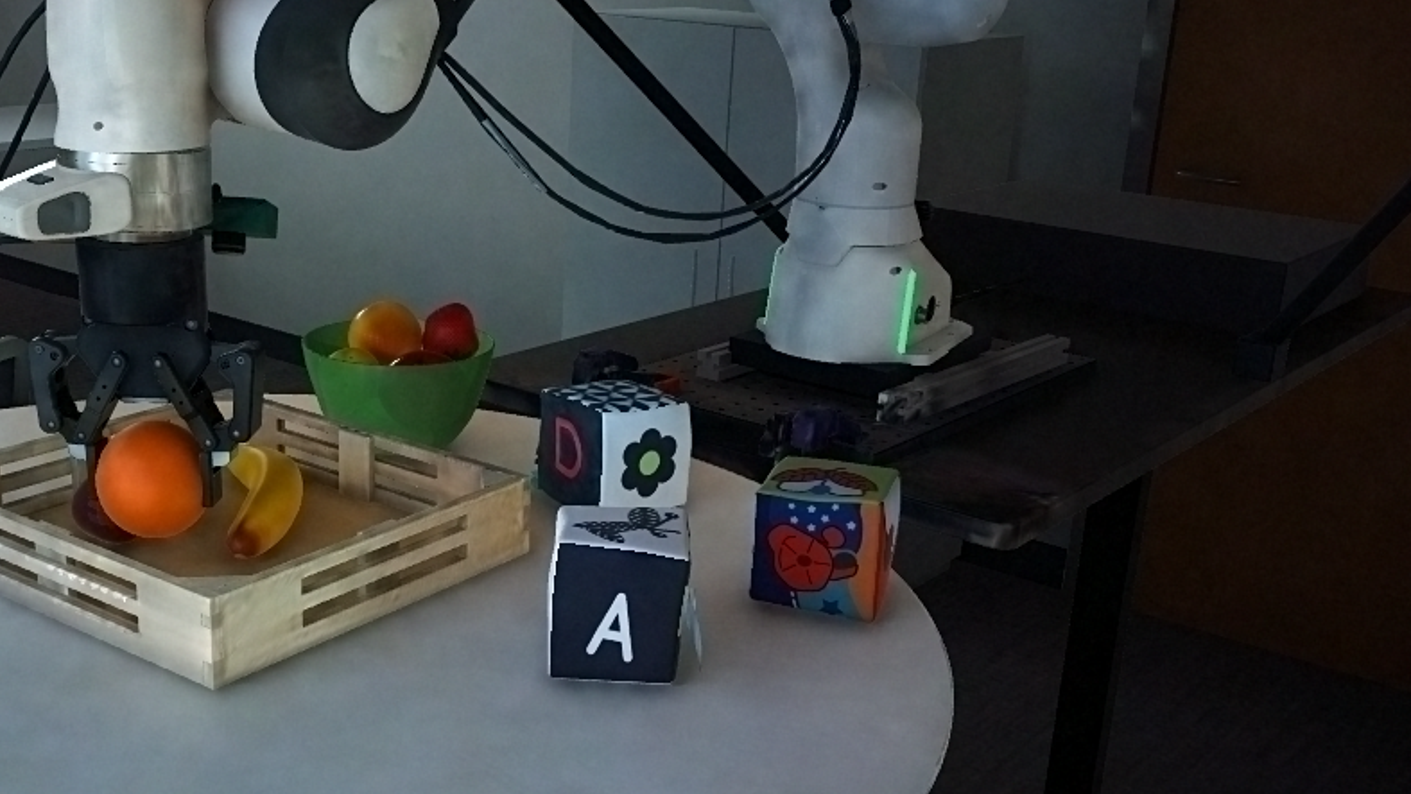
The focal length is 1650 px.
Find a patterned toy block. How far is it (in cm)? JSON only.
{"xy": [635, 459], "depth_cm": 117.9}
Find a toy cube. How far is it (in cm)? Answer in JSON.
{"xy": [630, 610], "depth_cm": 92.6}
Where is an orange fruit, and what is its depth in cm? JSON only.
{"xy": [140, 484], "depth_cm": 100.1}
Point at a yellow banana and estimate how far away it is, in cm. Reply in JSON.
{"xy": [278, 493], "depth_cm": 110.6}
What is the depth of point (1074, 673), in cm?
239.3
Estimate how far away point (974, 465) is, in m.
1.405
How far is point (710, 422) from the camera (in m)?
1.482
